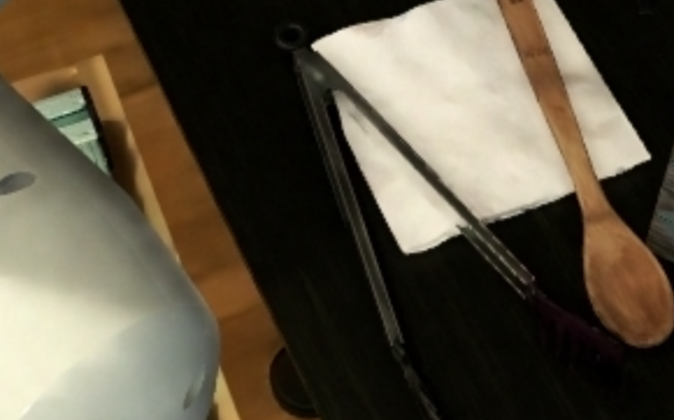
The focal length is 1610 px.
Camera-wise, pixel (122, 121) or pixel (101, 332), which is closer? pixel (101, 332)
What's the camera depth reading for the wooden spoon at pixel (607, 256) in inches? 37.5
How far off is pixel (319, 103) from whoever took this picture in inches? 39.5
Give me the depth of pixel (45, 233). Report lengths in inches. 17.1
